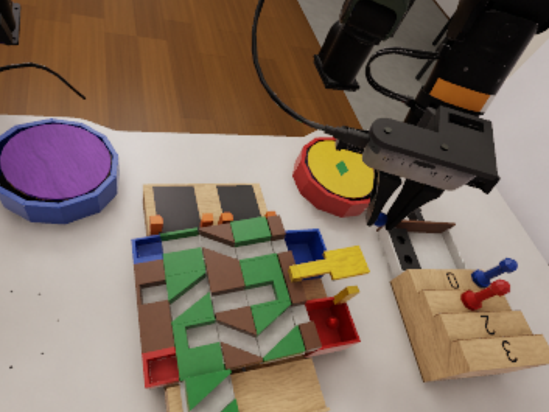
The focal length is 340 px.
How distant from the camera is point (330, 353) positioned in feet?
1.460

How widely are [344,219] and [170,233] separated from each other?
309 millimetres

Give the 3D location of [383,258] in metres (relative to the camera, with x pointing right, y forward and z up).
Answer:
(0.175, 0.577, -0.096)

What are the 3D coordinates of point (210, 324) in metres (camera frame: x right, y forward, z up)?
(-0.075, 0.368, -0.138)

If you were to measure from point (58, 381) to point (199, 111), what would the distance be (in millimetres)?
1573

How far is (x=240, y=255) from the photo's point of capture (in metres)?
0.423

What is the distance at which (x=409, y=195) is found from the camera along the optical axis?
0.382m

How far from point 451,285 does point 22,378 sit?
1.858 feet

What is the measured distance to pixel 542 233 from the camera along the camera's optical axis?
2.395 feet

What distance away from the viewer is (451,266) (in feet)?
1.986

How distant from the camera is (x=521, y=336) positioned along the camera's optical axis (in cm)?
46.3

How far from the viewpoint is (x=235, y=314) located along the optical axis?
14.40 inches

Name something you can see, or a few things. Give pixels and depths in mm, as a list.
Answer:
- wooden stepped box (464, 339): 428 mm
- maze (178, 206): 452 mm
- slant tile (218, 397): 322 mm
- green block (252, 238): 424 mm

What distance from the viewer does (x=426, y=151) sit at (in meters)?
0.274
